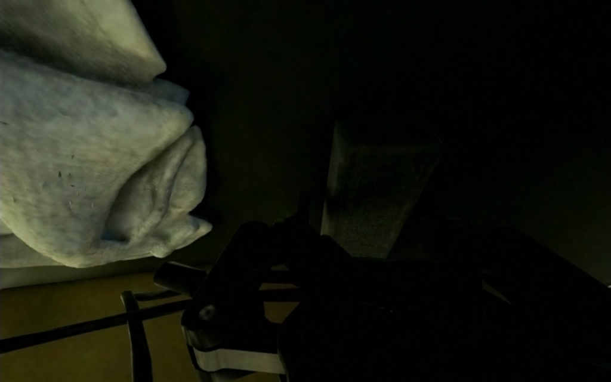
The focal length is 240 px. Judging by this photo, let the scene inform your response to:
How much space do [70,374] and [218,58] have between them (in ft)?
0.911

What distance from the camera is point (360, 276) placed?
0.265 feet

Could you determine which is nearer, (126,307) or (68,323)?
(126,307)

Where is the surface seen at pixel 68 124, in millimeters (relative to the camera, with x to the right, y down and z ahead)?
(-92, -26, 94)

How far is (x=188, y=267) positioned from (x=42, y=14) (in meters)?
0.109

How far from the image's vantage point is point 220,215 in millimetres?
194

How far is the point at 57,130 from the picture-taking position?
0.309ft

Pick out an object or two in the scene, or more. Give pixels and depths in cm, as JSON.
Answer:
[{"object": "grey block", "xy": [378, 173], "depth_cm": 12.8}]

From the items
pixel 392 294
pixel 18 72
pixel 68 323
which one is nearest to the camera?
pixel 392 294

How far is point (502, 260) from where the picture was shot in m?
0.114

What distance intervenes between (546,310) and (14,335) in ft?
1.344

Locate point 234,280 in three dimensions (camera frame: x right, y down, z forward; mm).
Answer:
(-24, 31, 84)

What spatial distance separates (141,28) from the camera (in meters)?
0.092

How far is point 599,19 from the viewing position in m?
0.105

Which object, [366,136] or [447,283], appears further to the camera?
[366,136]

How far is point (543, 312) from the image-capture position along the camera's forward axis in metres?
0.096

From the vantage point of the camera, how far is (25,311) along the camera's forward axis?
9.84 inches

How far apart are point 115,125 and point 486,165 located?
0.693 ft
